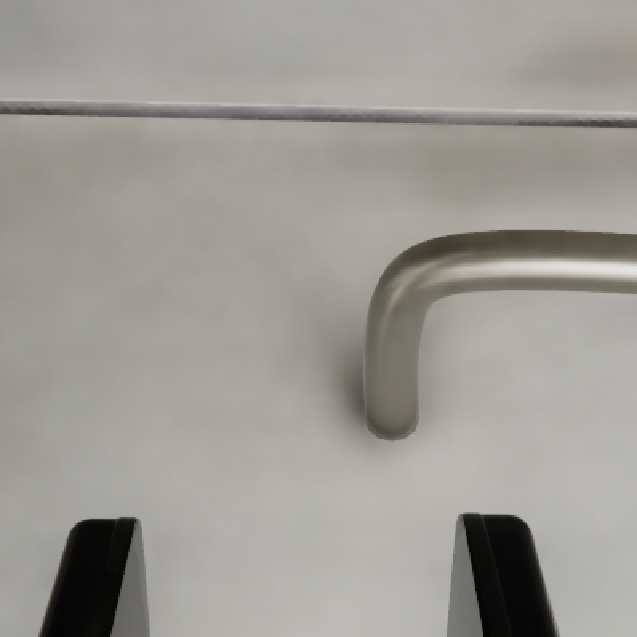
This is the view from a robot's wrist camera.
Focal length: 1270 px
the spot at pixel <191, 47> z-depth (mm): 259
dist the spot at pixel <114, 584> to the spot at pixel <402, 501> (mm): 78
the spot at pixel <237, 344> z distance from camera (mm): 201
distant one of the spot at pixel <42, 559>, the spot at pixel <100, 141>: spot at pixel <100, 141>
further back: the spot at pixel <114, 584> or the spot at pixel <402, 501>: spot at pixel <402, 501>
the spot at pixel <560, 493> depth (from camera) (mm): 180
